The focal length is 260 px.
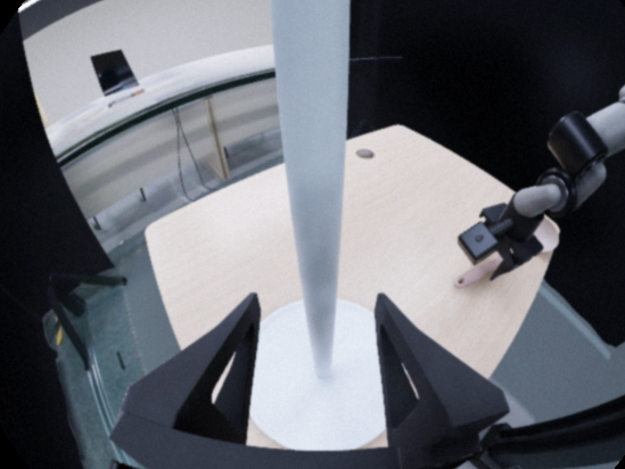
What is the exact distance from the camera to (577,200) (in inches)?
7.07

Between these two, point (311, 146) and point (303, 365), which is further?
point (303, 365)

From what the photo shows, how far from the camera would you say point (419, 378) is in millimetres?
63

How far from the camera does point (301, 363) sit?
29.7 cm

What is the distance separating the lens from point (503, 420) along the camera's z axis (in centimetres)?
56.5

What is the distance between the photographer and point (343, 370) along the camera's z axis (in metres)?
0.289

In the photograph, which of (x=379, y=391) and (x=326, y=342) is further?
(x=379, y=391)

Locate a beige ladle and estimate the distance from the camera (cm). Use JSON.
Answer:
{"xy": [480, 270], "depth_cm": 36.9}

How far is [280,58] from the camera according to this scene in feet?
0.171

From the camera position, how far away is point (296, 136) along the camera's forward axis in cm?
6.6

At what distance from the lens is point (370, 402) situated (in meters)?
0.259

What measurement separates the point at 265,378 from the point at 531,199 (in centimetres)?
38.9

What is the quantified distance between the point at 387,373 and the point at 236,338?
2.53 inches

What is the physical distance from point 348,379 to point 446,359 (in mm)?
258

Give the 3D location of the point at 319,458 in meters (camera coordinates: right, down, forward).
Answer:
(0.001, 0.046, 0.040)

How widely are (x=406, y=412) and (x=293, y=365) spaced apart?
0.774 feet

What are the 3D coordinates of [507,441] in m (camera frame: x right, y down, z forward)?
(0.542, 0.592, 0.415)

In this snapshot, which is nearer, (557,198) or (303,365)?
(557,198)
